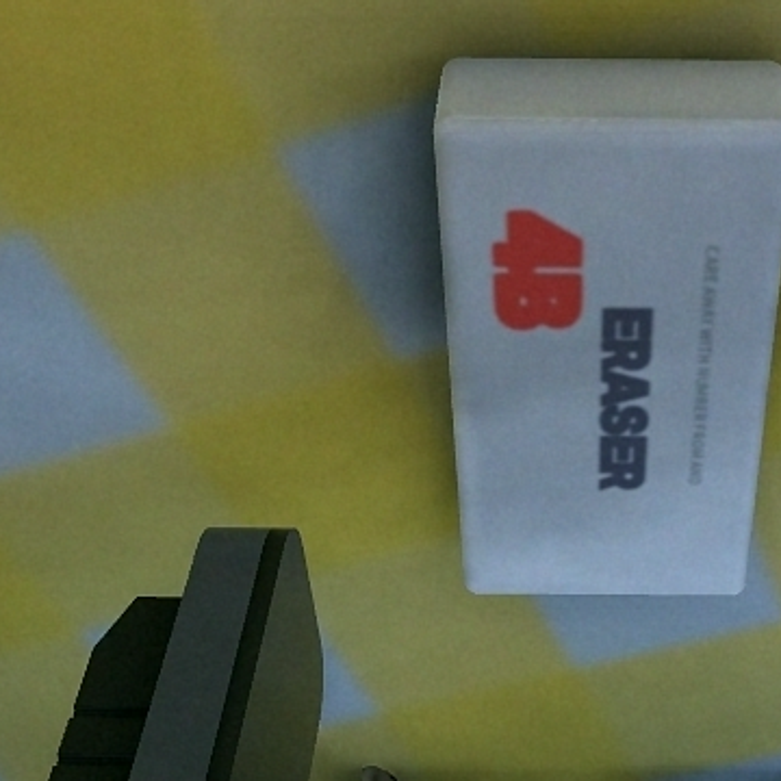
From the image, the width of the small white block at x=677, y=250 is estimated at 30 millimeters.
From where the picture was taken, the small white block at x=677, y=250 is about 132 millimeters away.
